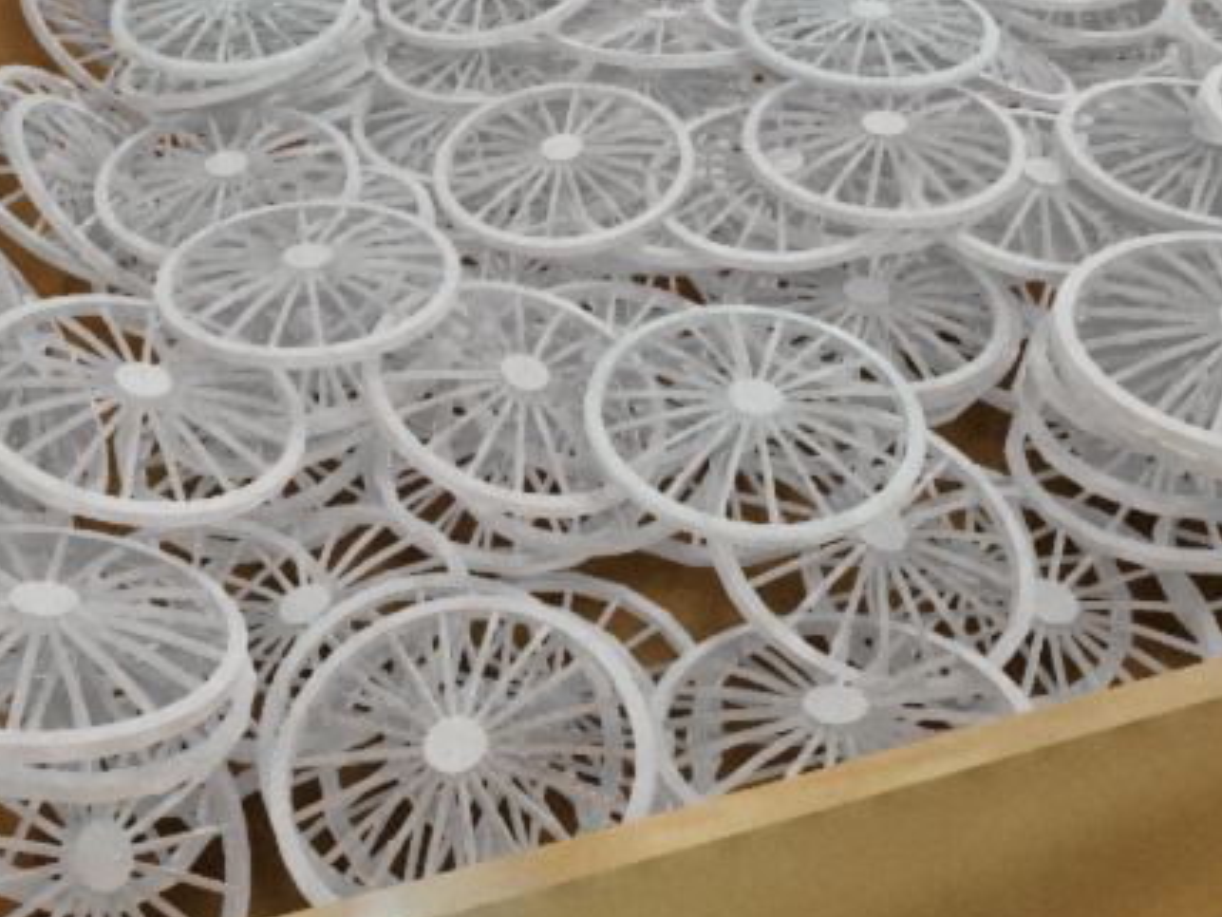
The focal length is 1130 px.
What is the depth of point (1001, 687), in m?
0.155
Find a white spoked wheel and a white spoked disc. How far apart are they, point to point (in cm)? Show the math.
White spoked wheel: pixel (554, 18), depth ≈ 24.6 cm
White spoked disc: pixel (571, 149), depth ≈ 22.1 cm
Offset across the image ≈ 3.5 cm
Depth offset = 24.6 − 22.1 = 2.5 cm
Distance = √(offset across the image² + depth offset²) = √(3.5² + 2.5²) = 4.3 cm
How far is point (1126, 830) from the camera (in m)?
0.112
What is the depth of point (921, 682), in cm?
16.1
